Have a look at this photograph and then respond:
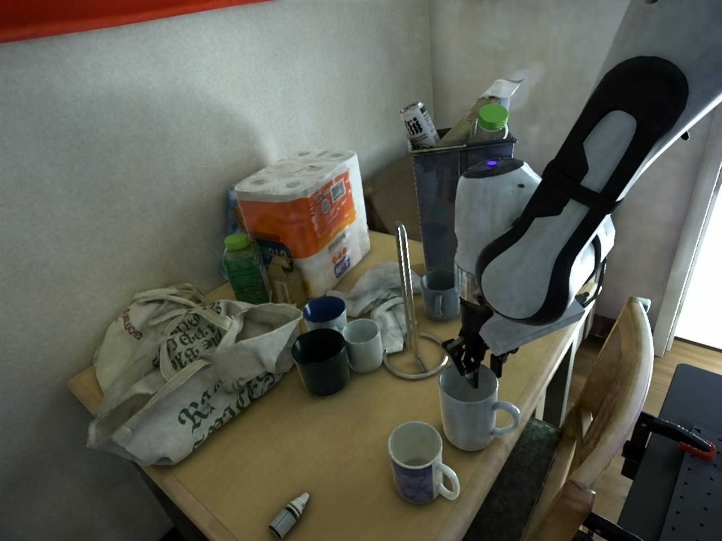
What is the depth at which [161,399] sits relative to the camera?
0.747 m

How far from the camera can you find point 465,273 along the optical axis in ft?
1.824

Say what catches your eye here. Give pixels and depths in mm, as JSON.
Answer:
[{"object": "tall white mug", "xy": [478, 406], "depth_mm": 631}, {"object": "small white mug", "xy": [363, 350], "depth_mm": 842}, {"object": "cream canvas bag", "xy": [224, 336], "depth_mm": 830}, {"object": "metal paper towel holder", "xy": [399, 246], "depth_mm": 775}, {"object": "toilet paper pack", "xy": [298, 212], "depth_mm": 1009}]

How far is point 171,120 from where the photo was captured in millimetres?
1053

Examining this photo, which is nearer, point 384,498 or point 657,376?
point 384,498

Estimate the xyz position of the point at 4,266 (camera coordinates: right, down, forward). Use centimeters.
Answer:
(-71.6, -0.9, 87.0)

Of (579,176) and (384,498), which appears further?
(384,498)

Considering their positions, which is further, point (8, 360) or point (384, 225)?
point (384, 225)

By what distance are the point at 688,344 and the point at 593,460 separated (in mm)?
1685

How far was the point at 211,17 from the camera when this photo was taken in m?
1.067

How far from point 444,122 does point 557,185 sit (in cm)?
167.3

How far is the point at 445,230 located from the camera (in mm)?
1024

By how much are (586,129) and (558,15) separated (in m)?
1.432

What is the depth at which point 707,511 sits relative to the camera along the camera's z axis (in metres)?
0.561

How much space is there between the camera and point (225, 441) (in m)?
0.783

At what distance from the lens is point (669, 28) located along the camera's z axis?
11.77 inches

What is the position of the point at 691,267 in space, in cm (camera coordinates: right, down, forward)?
(122.8, -1.2, 160.6)

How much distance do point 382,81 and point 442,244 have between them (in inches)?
33.93
